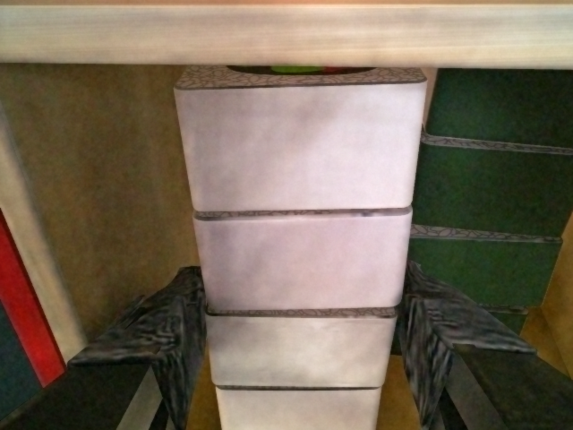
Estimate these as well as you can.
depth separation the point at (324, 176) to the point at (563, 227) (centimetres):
3.6
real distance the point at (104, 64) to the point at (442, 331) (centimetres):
7.0
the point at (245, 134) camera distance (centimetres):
7.2
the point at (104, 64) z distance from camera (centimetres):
8.0
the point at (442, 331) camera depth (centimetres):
7.6
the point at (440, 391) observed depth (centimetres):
7.8
